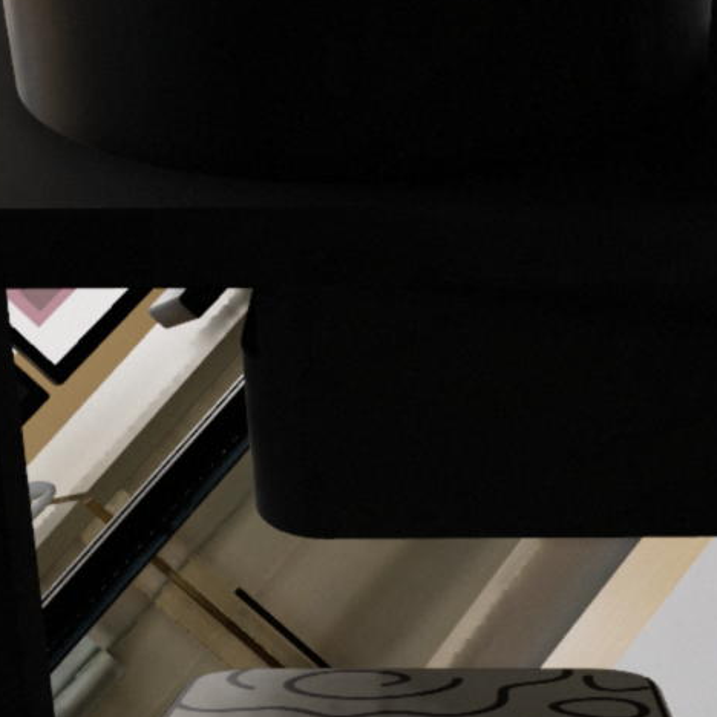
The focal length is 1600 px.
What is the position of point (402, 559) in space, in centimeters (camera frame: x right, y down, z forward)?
(5.1, 23.6, 187.1)

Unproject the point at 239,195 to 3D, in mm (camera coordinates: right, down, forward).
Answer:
(-8, -11, 111)

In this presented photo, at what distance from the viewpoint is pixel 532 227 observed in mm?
108

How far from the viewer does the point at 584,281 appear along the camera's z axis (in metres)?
0.110

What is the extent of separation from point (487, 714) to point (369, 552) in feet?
5.325

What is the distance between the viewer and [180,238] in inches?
4.34

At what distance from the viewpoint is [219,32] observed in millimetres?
109

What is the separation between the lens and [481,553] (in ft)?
6.270

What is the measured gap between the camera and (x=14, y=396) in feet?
0.604

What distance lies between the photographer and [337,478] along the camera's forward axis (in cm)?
11.9

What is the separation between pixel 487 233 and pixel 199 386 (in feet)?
5.554

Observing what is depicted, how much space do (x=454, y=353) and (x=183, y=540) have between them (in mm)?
1687

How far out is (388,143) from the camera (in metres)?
0.111

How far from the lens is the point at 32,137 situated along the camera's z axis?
0.400ft

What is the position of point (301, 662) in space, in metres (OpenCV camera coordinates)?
(-0.065, 0.343, 1.800)

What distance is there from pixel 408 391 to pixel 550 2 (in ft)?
0.094
